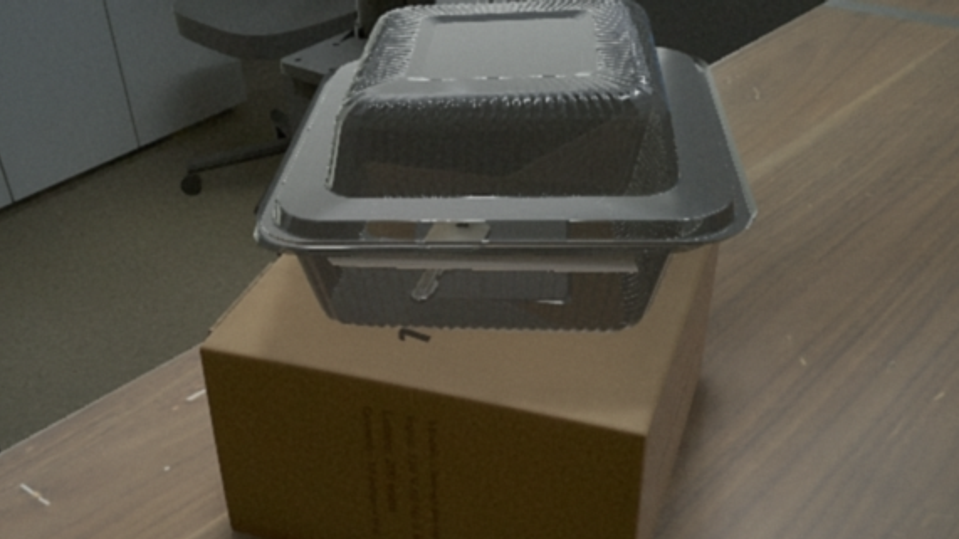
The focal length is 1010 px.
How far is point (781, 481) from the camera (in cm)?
38.5
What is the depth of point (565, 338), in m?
0.327
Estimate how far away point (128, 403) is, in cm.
47.0
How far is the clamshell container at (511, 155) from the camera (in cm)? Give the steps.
Actual span ~ 14.8 cm
Edges: (280, 166), (742, 166)
Span in the image = 742 - 280 = 462 px
Depth = focal length * actual span / span in the image = 1010 * 14.8 / 462 = 32.4 cm
